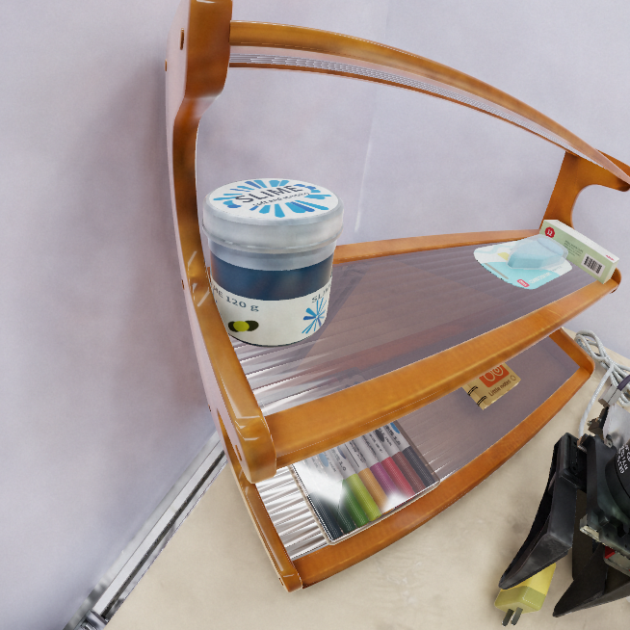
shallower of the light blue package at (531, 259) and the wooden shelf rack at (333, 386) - The wooden shelf rack.
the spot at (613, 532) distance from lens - 10 cm.
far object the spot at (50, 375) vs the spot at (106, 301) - The spot at (106, 301).
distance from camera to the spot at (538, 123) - 12 cm.
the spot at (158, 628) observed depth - 14 cm.
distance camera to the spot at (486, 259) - 28 cm.
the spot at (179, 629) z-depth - 14 cm.
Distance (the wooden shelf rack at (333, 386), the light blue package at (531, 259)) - 25 cm.
